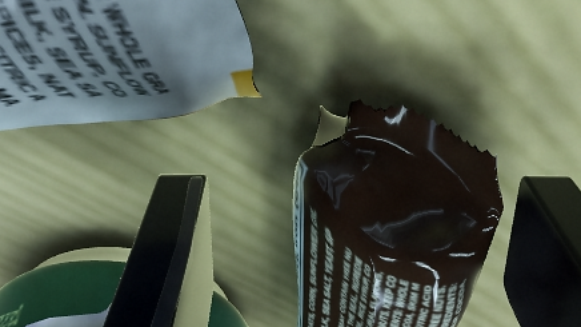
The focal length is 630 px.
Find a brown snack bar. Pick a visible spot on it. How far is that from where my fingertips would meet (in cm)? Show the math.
Where the fingertips would meet: pixel (357, 223), depth ≈ 9.9 cm
Brown snack bar: pixel (416, 200), depth ≈ 9.2 cm
Forward = object depth − fingertip depth = 9.2 − 9.9 = -0.7 cm
Right of the fingertips ≈ 0.8 cm
Down from the fingertips ≈ -0.5 cm
Straight-line distance = √(forward² + right² + down²) = √((-0.7)² + 0.8² + (-0.5)²) = 1.2 cm
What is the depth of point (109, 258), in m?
0.124
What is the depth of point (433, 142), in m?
0.090
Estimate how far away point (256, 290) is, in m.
0.140
